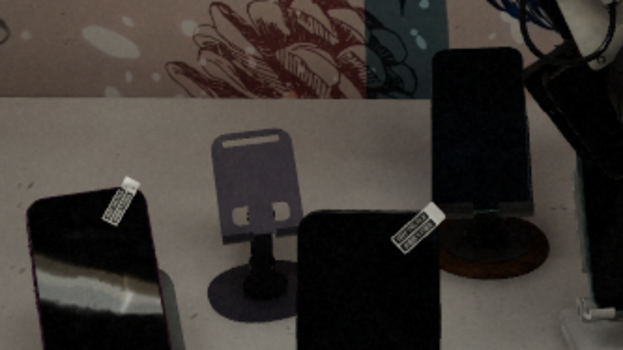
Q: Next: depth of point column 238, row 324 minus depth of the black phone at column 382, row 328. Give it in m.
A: 0.234 m
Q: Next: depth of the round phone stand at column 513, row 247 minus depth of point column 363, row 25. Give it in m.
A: -0.329 m
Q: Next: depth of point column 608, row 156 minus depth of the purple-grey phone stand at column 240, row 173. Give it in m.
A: -0.247 m
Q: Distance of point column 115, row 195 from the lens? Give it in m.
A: 0.701 m
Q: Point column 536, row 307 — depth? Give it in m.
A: 0.809 m
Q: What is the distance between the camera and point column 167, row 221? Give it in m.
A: 0.955 m
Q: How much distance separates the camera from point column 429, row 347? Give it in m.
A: 0.574 m
